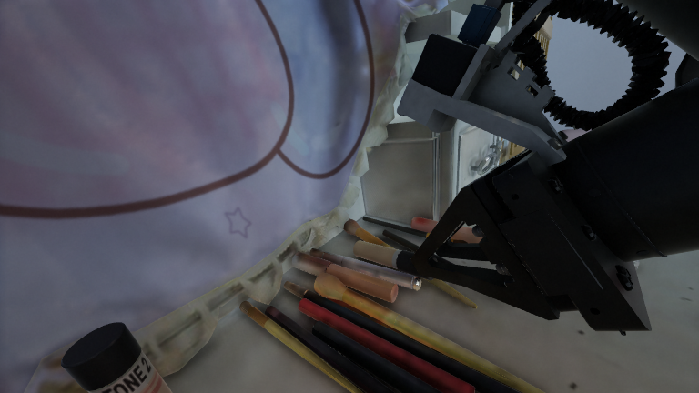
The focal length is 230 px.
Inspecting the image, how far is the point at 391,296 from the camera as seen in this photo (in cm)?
17.8

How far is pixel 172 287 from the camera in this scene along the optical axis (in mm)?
147

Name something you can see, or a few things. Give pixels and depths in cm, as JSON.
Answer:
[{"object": "red pencil", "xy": [432, 375], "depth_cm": 12.5}, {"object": "large yellow handled brush", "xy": [321, 286], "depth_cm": 19.1}, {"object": "thin yellow handled brush", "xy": [273, 329], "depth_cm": 17.0}]

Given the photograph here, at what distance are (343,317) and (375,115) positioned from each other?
174 mm

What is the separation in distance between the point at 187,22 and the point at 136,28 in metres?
0.031

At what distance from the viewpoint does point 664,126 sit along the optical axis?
0.078 metres

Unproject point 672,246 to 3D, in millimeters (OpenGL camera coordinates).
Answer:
(114, -18, -83)

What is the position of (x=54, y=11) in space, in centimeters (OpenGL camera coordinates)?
(-12.1, 7.6, -9.5)

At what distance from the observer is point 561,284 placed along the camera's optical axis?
0.274 ft

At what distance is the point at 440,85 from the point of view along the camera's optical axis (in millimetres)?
130

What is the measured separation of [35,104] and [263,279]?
5.97 inches

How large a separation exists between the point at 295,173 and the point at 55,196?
0.141m

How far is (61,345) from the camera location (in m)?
0.121

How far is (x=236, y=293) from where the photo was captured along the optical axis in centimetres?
17.2

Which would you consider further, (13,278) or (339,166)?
(339,166)

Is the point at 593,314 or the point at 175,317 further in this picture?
the point at 175,317

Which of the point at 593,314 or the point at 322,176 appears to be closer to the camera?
the point at 593,314

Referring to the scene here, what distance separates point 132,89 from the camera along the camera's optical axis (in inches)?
4.53
